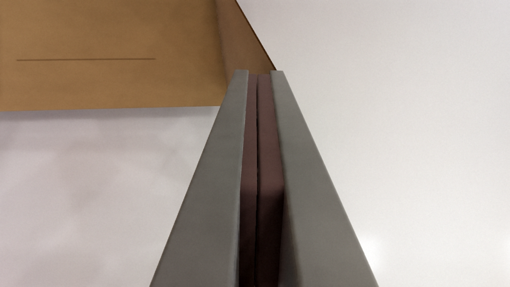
The z-distance from the camera to the spot at <156, 74> is 16.2 centimeters.
The z-distance from the camera to the spot at <24, 99> is 17.4 centimeters.
The z-distance from the camera to the spot at <61, 107> is 18.0 centimeters.
The horizontal offset in the image from the tool tip to the spot at <61, 107> is 9.5 centimeters to the left.
In the photo, the spot at <24, 99> is found to the left of the gripper.
Relative to the jaws, the side-to-side position of the spot at <156, 74> is 4.4 centimeters to the left.
